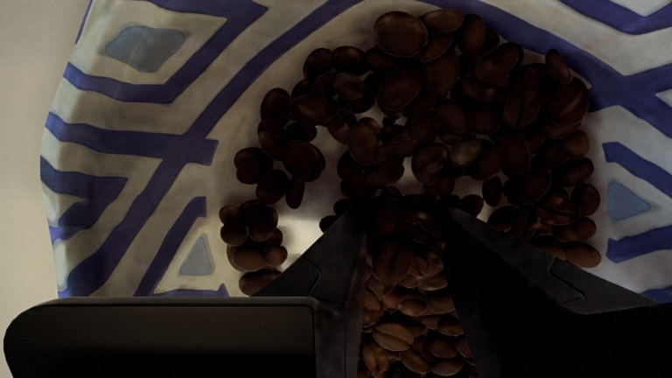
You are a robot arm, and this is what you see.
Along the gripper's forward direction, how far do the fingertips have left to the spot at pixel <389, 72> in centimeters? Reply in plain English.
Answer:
0.7 centimetres or so.
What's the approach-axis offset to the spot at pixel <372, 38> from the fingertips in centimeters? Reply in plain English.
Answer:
Approximately 1.1 centimetres.
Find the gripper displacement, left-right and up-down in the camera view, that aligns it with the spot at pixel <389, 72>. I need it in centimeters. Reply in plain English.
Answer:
Move the gripper 0.4 centimetres to the left and 3.9 centimetres up.
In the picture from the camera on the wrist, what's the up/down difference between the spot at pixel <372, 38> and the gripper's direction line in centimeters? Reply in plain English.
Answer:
Just 4.7 centimetres up.
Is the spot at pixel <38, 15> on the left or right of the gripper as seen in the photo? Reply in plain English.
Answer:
The spot at pixel <38, 15>? left.
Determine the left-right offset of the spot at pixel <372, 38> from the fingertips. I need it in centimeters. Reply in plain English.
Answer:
I'd say 0.8 centimetres to the left.
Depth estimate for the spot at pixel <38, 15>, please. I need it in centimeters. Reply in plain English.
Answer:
The spot at pixel <38, 15> sits about 10.6 centimetres away.
